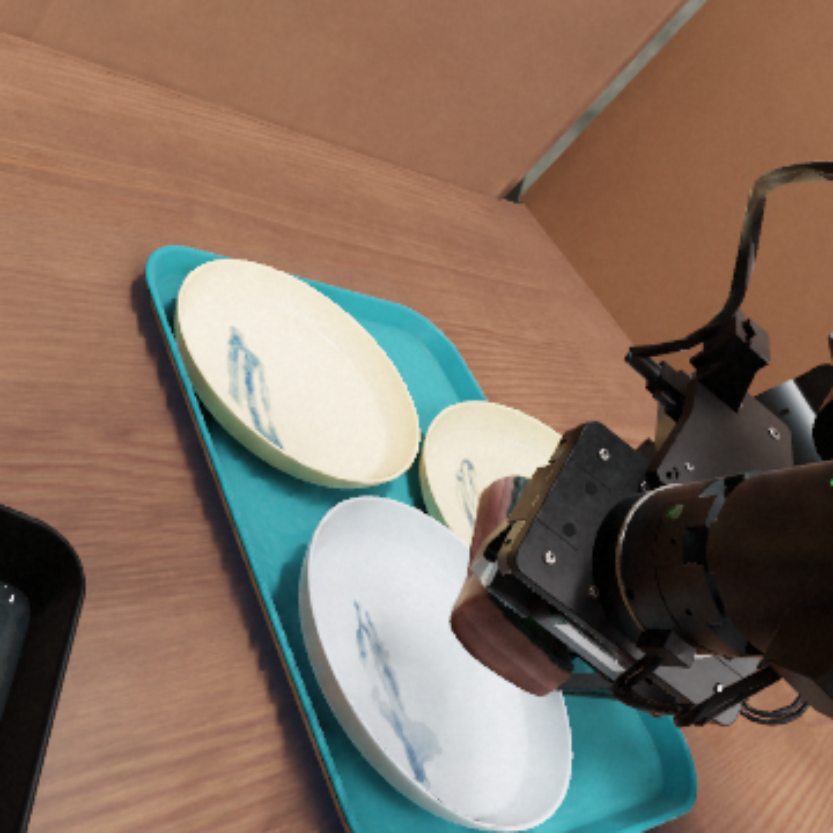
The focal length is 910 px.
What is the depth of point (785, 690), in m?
0.748
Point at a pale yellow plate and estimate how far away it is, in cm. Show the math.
Position in the image: (262, 350)
Endpoints: (183, 282), (402, 473)
Span in pixels = √((402 - 183)² + (473 - 282)²) = 291 px
Actual span ≈ 18.3 cm
Distance from the camera = focal length · actual span / span in pixels = 910 · 18.3 / 291 = 57.2 cm
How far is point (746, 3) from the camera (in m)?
1.018
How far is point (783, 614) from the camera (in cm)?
24.3
